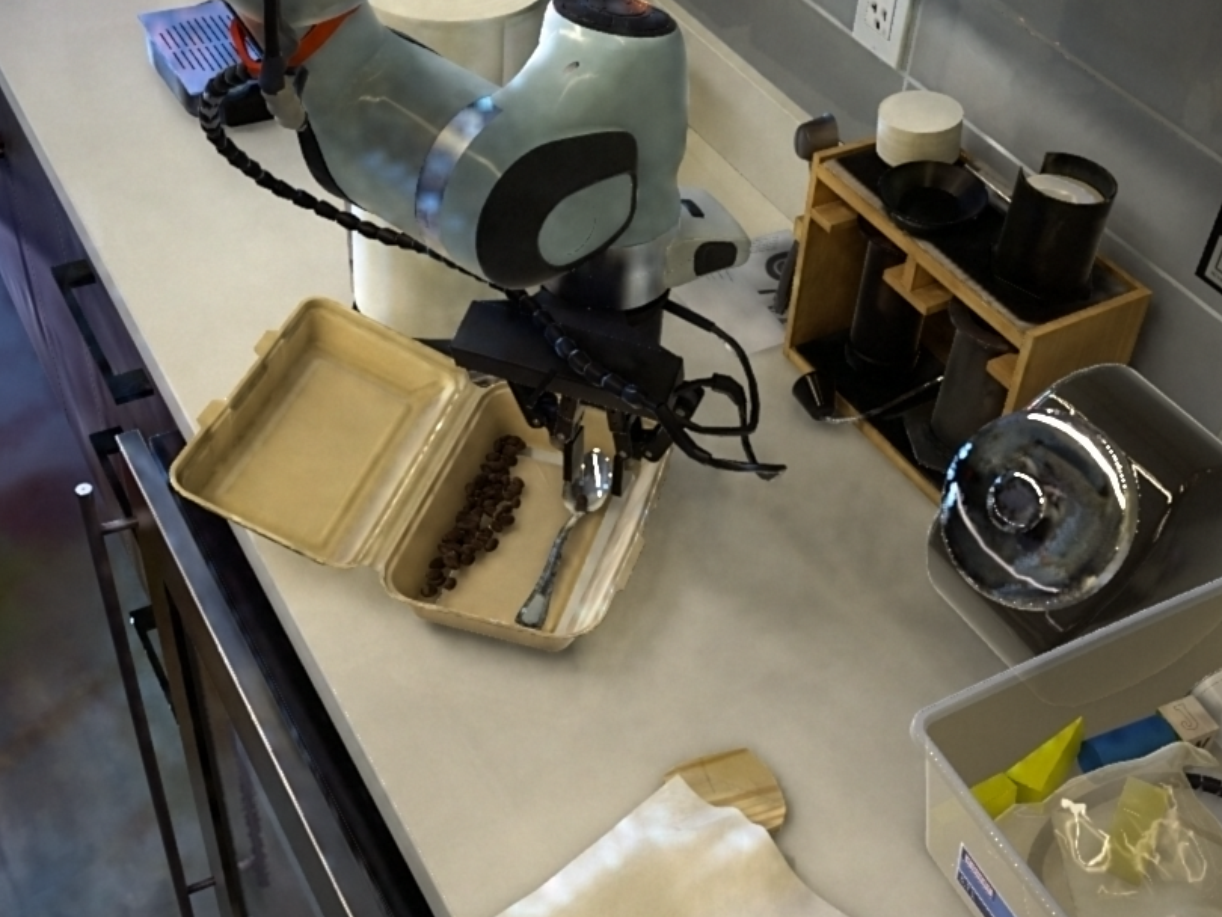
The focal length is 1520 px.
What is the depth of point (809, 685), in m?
1.029
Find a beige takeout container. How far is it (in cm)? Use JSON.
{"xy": [338, 424], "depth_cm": 111.3}
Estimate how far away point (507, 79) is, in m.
1.062
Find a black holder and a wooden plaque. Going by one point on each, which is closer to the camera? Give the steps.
Black holder: at (1038, 270), depth ≈ 104.4 cm
Wooden plaque: at (743, 792), depth ≈ 94.8 cm
Compare the depths: 94.8 < 104.4
Closer: wooden plaque
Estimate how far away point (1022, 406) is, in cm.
106.5
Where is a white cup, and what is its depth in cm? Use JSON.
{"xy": [1218, 691], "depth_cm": 100.3}
